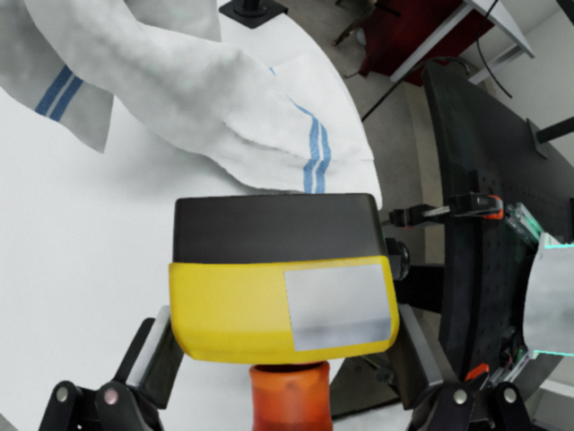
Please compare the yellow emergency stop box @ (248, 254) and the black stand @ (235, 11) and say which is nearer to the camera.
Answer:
Between the yellow emergency stop box @ (248, 254) and the black stand @ (235, 11), the one closer to the camera is the yellow emergency stop box.
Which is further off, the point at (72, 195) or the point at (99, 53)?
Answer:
Of the point at (72, 195) and the point at (99, 53), the more remote from the camera is the point at (72, 195).
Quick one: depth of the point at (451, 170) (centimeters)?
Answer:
The point at (451, 170) sits 22.5 centimetres from the camera.
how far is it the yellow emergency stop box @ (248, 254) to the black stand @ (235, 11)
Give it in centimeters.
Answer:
The segment joining the yellow emergency stop box @ (248, 254) and the black stand @ (235, 11) has a length of 37.3 centimetres.
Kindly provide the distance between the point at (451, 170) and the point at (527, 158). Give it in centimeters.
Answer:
The straight-line distance between the point at (451, 170) and the point at (527, 158) is 27.1 centimetres.
